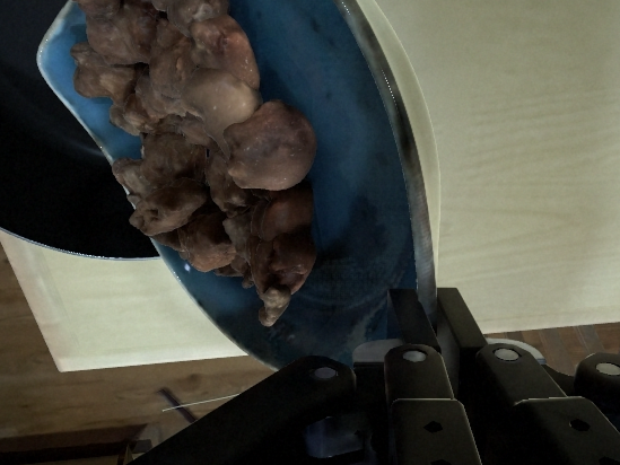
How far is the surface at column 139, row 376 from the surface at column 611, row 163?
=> Approx. 147.7 centimetres
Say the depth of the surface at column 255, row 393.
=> Approx. 10.8 centimetres
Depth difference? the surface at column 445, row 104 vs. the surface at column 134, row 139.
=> Approx. 10.3 centimetres
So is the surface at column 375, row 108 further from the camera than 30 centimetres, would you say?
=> Nope
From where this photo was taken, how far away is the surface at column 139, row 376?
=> Approx. 166.8 centimetres
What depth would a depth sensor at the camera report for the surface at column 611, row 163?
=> Approx. 42.6 centimetres
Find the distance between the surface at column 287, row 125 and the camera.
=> Approx. 21.2 centimetres
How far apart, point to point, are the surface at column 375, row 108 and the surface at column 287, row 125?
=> Approx. 3.6 centimetres
